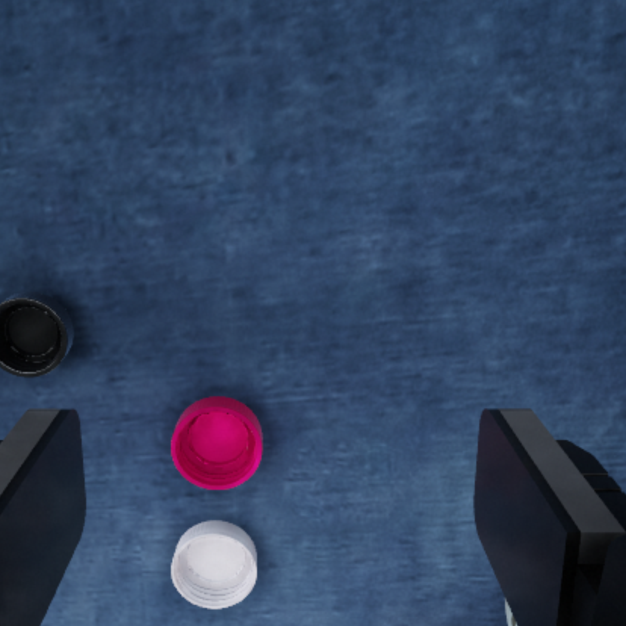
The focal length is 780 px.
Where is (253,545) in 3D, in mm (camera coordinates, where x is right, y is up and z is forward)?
(-23, -90, 302)

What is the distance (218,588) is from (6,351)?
125 mm

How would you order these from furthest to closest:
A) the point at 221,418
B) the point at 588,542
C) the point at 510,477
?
the point at 221,418 → the point at 510,477 → the point at 588,542

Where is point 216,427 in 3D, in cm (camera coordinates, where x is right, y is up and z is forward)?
(-3.6, -4.3, 28.9)

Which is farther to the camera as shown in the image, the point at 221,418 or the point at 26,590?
the point at 221,418

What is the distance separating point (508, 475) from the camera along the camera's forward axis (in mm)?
109

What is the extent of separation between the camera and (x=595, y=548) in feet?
0.29

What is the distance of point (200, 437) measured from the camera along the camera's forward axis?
0.29 m

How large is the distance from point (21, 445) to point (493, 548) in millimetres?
70

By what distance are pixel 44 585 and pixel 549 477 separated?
0.07 metres

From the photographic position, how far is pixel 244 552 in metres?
0.30

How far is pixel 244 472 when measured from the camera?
286 millimetres

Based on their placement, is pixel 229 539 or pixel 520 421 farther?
pixel 229 539

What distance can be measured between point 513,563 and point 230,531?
20.3cm

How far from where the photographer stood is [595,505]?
9.3 centimetres

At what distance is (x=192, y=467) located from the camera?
28.9 centimetres

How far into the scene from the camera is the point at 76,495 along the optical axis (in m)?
0.12
